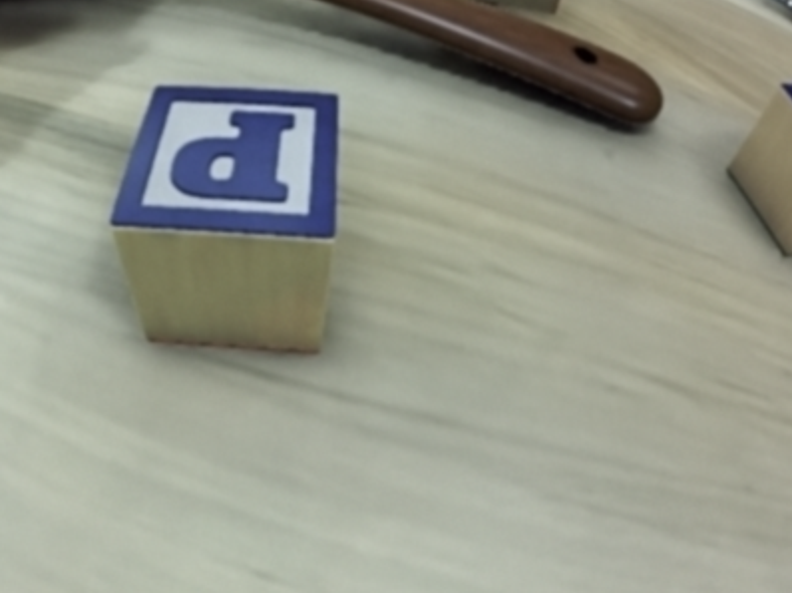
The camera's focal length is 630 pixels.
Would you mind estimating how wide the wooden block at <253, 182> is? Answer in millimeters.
29
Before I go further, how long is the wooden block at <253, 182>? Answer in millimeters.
41
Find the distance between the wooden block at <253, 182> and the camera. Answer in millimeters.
83
